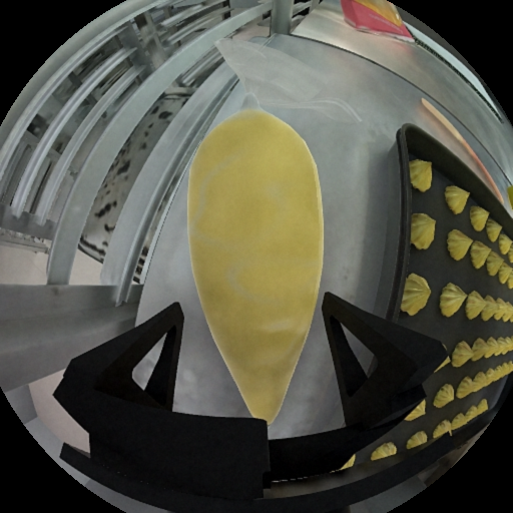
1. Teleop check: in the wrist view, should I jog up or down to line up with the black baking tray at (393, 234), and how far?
0.034 m up
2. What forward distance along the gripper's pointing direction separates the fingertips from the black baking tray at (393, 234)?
around 0.034 m
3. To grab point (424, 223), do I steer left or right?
right
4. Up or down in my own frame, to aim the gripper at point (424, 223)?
up
